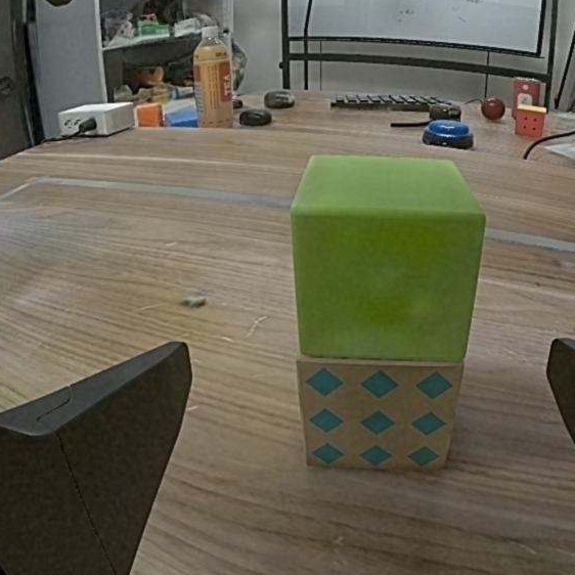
Based on this photo, what's the distance between the orange drink bottle near [214, 70] and the green block near [380, 250] (m)? -> 0.773
What's the z-distance of the white box near [111, 115] from the camera (m)? -> 0.742
Distance of the black keyboard near [389, 101] from camera < 0.5 m? Return a boolean. -> False
How far is the green block near [380, 250] from me, looking through this camera (m)? -> 0.131
how far away is the patterned cube near [389, 423] from the camera in this shot
Measure in m. -> 0.163
Tell me how far into the scene the surface at [380, 365] sits, measured from the camera. Measure in m. -> 0.151
Of the surface at [383, 532] and the orange drink bottle near [214, 70], which sits deeper in the scene? -> orange drink bottle near [214, 70]
How far off is the patterned cube near [389, 423] from the black keyboard near [389, 101] (m)? -> 0.991
